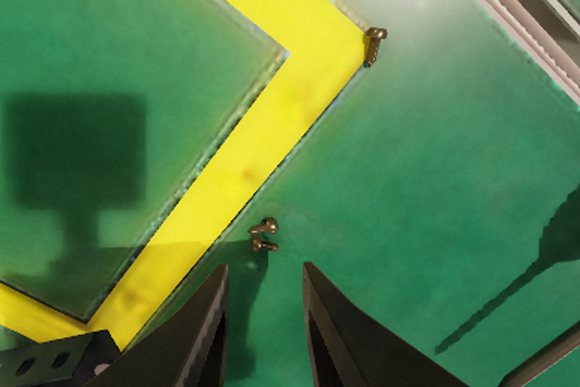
In which direction and by how much should the end effector translate sideways to align with the small screw at <375, 35>, in centimetres?
Right: 3.6 centimeters.
Say how the jaws should travel, in their own frame, to arrive at the point at <258, 321>. Measure in centimetres.
Left: 0.2 centimeters; down: 4.9 centimeters; forward: 2.5 centimeters.
sideways + vertical offset from gripper axis to the point at <301, 351>
Measure in centimetres.
Right: 1.9 centimeters; down: 6.8 centimeters.
gripper-frame offset to the point at <507, 315>, in centimetres?
Right: 11.5 centimeters; down: 4.7 centimeters; forward: 2.6 centimeters.
how far is the small screw at <375, 35> in front of gripper along the direction its pointing
Measure in centimetres.
Approx. 3.0 centimeters.
So how far away from us is the point at <301, 351> in this picture, in centimetres?
Approx. 16.1 centimeters.
